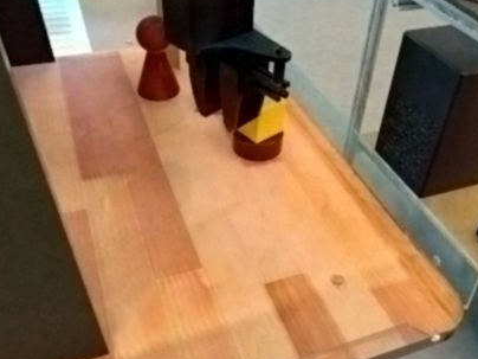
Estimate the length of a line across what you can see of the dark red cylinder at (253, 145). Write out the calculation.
True size ≈ 4.0 cm
Endpoints: (231, 145), (282, 145)
Size in the image = 282 − 231 = 51 px
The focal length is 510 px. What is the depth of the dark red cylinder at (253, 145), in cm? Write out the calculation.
Depth = focal length × true size / size in the image = 510 × 4.0 / 51 = 40.0 cm
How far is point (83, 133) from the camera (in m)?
0.411
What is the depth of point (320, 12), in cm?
203.5
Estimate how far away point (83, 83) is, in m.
0.471
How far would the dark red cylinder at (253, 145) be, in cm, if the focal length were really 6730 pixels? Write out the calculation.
Depth = focal length × true size / size in the image = 6730 × 4.0 / 51 = 527.8 cm
